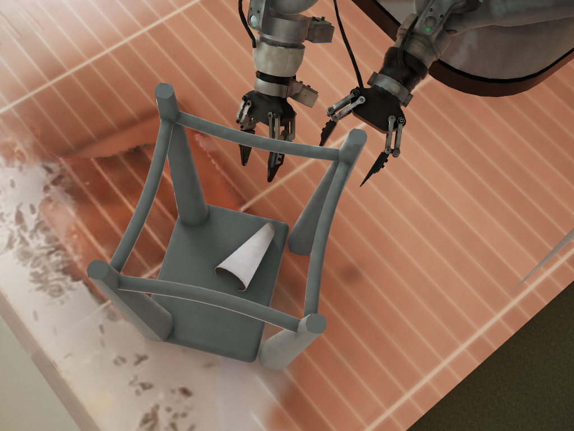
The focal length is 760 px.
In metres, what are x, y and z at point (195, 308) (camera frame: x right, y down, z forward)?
(-0.138, 0.141, 1.158)

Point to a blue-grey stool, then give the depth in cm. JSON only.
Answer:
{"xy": [185, 296], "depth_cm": 91.9}

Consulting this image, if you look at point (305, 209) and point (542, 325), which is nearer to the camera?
point (305, 209)

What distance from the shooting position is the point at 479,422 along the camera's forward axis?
114.8cm

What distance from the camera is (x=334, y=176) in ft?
3.303

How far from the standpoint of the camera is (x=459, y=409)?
1.155 metres

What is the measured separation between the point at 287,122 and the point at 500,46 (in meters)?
0.371

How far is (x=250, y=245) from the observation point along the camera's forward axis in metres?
1.171

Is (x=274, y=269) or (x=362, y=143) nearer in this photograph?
(x=362, y=143)

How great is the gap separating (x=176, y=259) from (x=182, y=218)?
0.219ft

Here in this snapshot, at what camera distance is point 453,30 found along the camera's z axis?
3.646 ft

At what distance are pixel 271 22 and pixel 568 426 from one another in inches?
29.35

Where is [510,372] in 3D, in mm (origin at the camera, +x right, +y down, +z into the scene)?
(347, 243, 1186)

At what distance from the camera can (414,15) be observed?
1099 millimetres

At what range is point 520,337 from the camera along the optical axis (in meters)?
1.212

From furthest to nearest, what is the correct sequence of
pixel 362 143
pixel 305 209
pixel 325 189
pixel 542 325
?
pixel 542 325 > pixel 305 209 > pixel 325 189 > pixel 362 143

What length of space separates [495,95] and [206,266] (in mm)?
587

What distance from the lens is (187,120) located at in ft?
3.362

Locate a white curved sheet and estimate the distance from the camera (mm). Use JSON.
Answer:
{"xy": [253, 255], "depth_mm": 1164}
